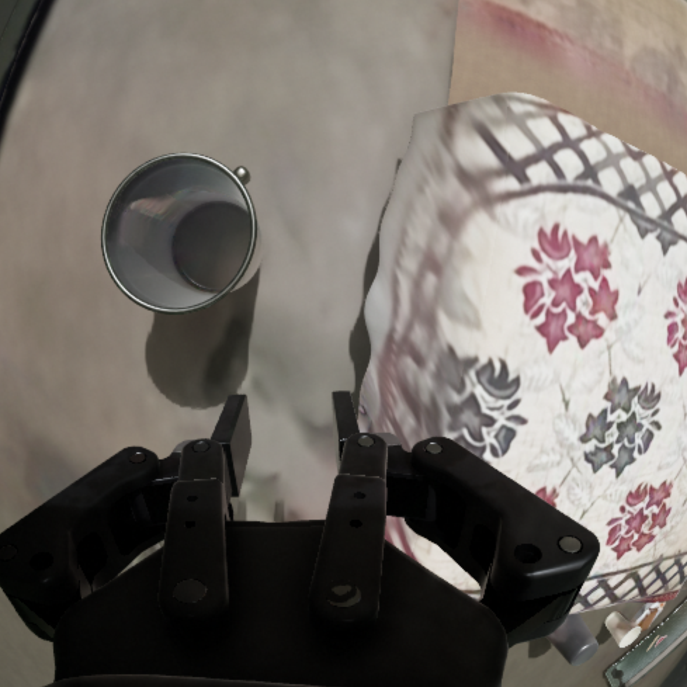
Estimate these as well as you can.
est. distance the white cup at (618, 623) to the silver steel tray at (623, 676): 371 mm.
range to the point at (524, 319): 279 mm.
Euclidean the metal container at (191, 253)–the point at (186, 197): 69 mm.
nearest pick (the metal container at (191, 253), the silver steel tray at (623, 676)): The metal container.
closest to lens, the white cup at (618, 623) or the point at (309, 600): The point at (309, 600).
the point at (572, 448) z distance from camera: 310 mm.
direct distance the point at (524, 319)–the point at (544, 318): 18 mm.
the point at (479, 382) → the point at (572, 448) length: 114 mm.
